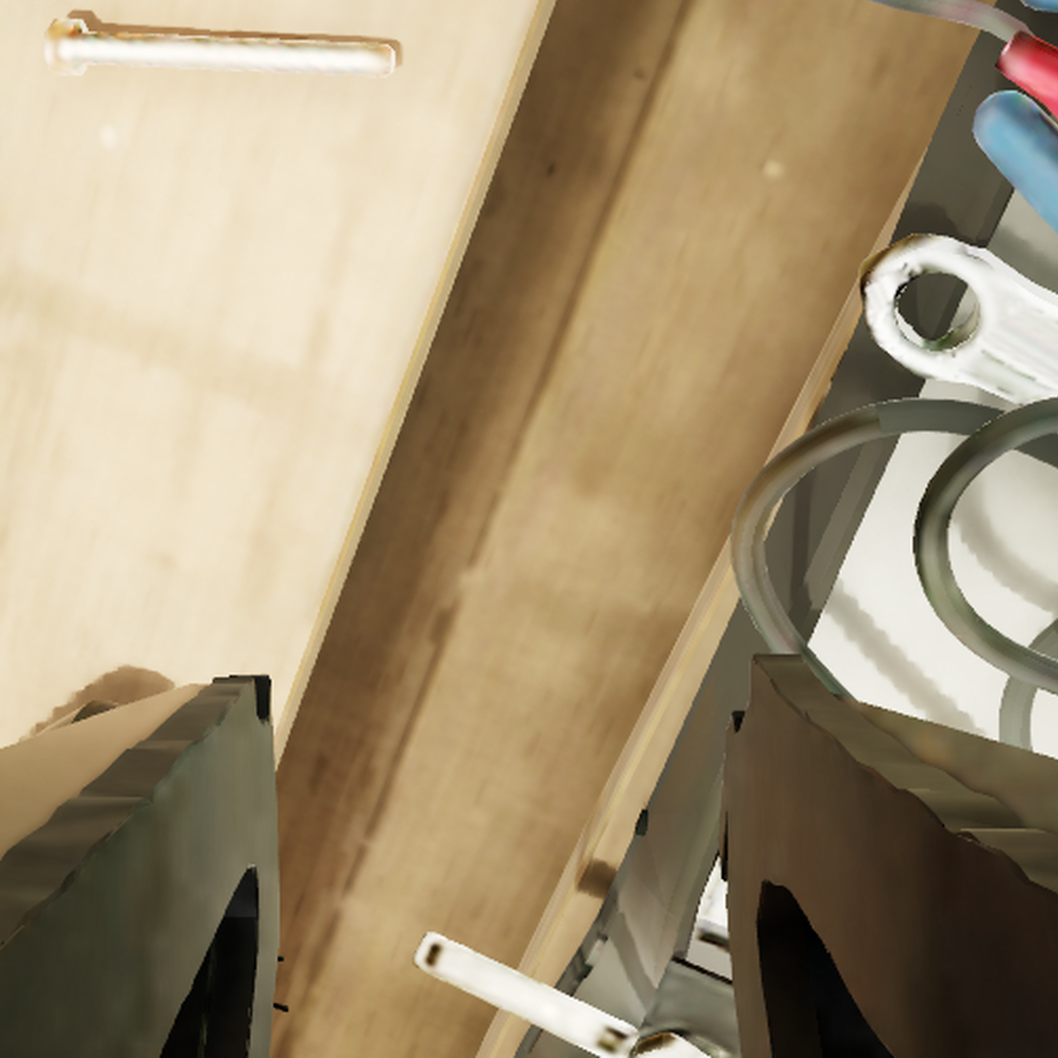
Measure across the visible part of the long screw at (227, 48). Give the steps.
Real size ≈ 4.9 cm
Edge pixels: (44, 47), (393, 49)
Size in the image = √((393 − 44)² + (49 − 47)²) = 349 px
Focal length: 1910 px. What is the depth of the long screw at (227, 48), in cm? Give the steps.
Distance = focal length × real size ÷ size in the image = 1910 × 4.9 ÷ 349 = 26.8 cm
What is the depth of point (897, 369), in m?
0.253
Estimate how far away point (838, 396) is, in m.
0.270
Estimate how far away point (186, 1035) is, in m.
0.092
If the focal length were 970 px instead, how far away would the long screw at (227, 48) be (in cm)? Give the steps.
Distance = focal length × real size ÷ size in the image = 970 × 4.9 ÷ 349 = 13.6 cm
